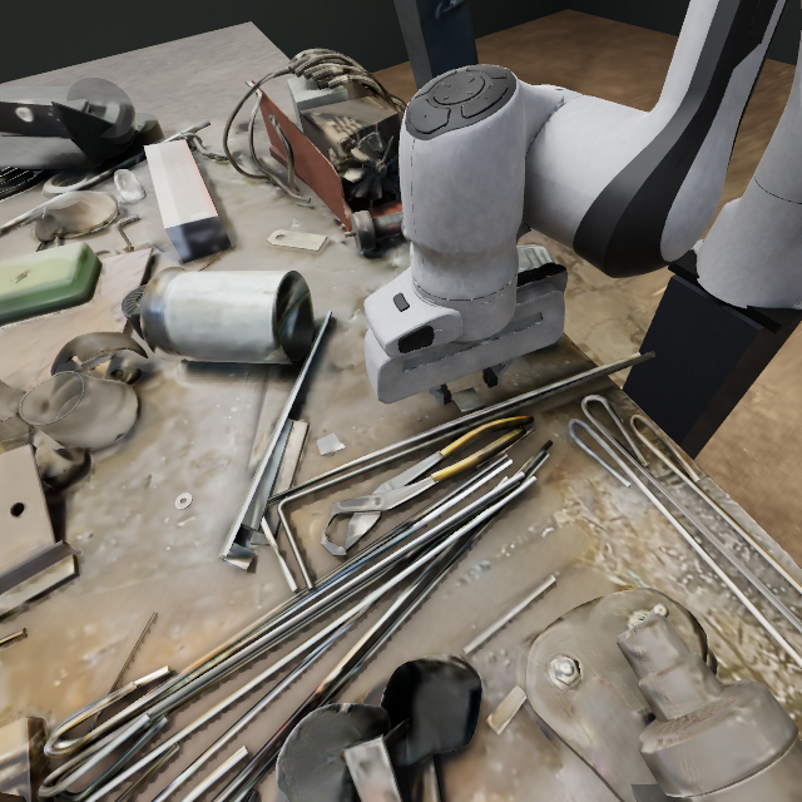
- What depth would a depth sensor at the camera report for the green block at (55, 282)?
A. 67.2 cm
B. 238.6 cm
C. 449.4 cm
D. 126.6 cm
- A. 67.2 cm
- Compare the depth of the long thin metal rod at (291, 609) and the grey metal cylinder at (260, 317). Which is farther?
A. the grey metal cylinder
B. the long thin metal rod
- A. the grey metal cylinder
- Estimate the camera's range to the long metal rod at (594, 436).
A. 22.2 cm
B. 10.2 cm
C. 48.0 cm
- C. 48.0 cm
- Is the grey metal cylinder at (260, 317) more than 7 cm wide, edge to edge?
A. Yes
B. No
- A. Yes
